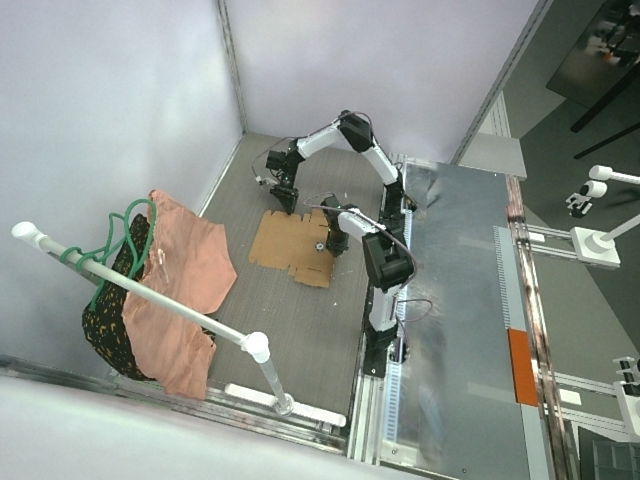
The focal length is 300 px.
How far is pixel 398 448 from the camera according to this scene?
82.8 centimetres

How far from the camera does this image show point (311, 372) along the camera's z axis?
3.034 feet

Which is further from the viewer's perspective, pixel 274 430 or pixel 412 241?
pixel 412 241

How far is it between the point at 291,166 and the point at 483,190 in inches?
34.37

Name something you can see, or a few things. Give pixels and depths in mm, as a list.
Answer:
- clothes rack (258, 339): 416 mm
- green clothes hanger (132, 272): 552 mm
- brown cardboard box (276, 247): 1151 mm

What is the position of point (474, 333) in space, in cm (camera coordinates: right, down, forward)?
(51.6, 31.2, 100.7)

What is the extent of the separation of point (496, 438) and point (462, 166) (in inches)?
42.98

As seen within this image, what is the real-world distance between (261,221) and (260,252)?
0.138 m

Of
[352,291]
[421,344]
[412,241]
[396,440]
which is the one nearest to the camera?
[396,440]

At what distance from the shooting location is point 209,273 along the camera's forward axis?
3.345 feet

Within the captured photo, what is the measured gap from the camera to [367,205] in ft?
4.212

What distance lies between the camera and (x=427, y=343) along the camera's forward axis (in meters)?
0.983

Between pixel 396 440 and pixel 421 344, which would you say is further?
pixel 421 344

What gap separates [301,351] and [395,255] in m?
0.472

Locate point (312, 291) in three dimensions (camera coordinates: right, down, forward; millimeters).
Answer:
(-26, 182, 1066)

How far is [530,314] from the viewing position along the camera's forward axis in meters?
1.063

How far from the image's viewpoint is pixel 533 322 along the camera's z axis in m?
1.040

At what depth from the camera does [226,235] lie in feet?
3.854
